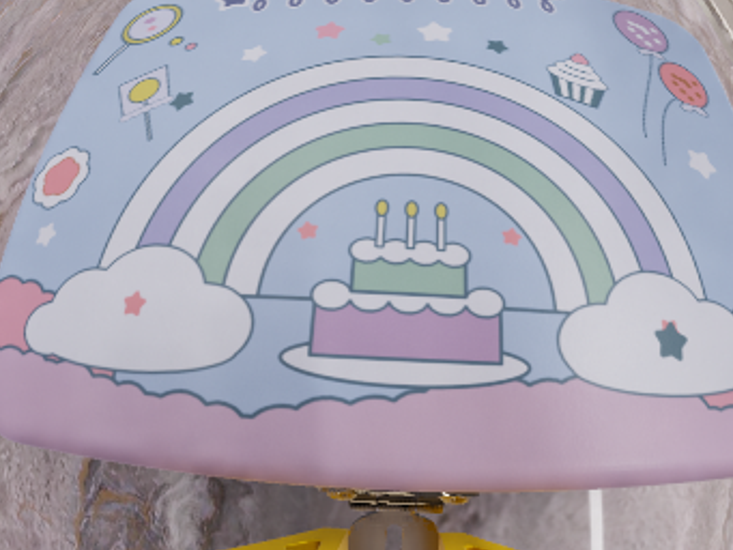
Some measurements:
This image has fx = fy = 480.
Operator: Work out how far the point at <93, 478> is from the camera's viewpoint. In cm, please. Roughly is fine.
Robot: 14 cm.
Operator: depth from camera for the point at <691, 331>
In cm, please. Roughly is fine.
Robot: 7 cm.
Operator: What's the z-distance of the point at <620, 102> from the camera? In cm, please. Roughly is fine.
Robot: 9 cm.
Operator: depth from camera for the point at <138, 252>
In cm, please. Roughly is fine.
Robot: 8 cm.
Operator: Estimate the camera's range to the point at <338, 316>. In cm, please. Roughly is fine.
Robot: 7 cm.
